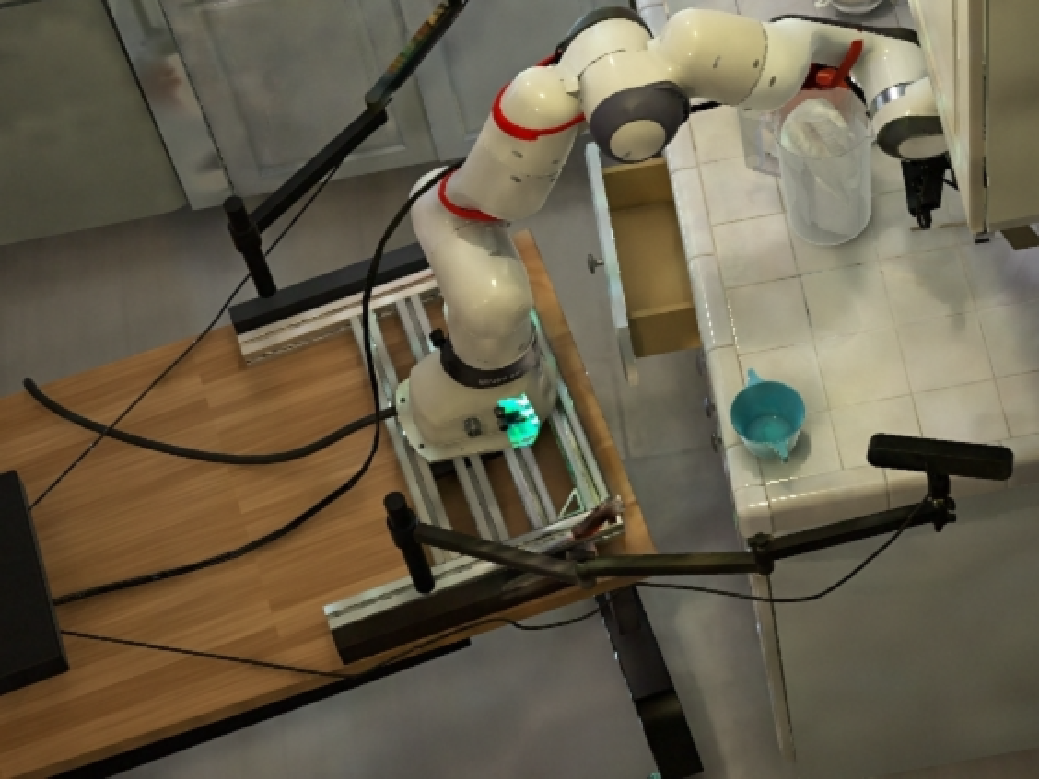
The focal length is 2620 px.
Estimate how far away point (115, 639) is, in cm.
353.9
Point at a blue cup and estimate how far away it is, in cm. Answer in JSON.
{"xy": [776, 422], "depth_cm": 347.2}
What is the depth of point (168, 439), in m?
3.730
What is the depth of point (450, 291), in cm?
331.3
